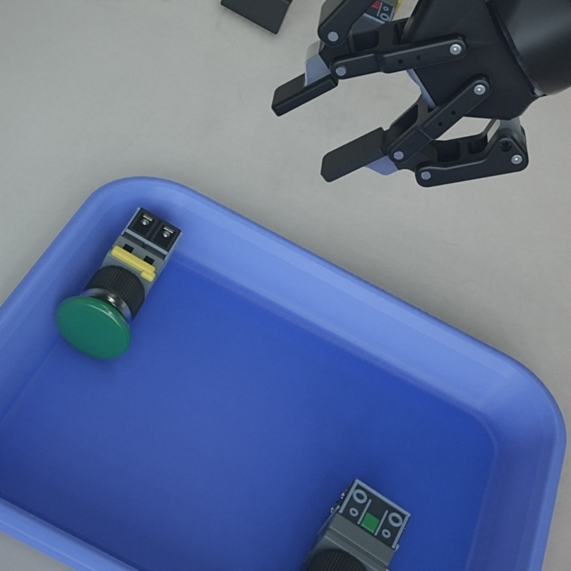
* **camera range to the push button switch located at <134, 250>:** 21 inches
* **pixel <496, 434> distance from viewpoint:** 23 inches
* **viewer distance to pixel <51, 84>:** 25 inches
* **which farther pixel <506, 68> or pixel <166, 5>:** Pixel <166, 5>
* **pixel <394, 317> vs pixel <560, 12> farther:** Pixel <394, 317>
